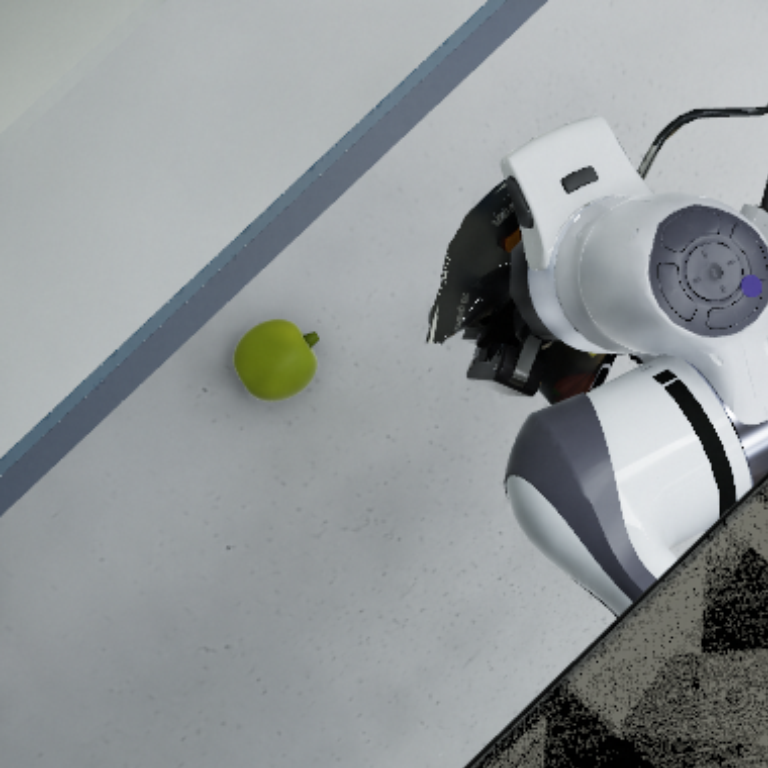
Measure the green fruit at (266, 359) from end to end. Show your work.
Physical size ≈ 6.2 cm
Endpoints: (232, 357), (317, 363)
Size in the image = √((317 − 232)² + (363 − 357)²) = 85 px
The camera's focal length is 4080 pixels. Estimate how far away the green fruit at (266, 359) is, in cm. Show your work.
Depth = focal length × physical size / size in the image = 4080 × 6.2 / 85 = 297.6 cm
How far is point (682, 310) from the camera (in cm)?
213.5
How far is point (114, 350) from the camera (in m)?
2.35
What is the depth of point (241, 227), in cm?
236.8
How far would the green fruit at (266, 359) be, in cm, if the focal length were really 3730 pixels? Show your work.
Depth = focal length × physical size / size in the image = 3730 × 6.2 / 85 = 272.1 cm
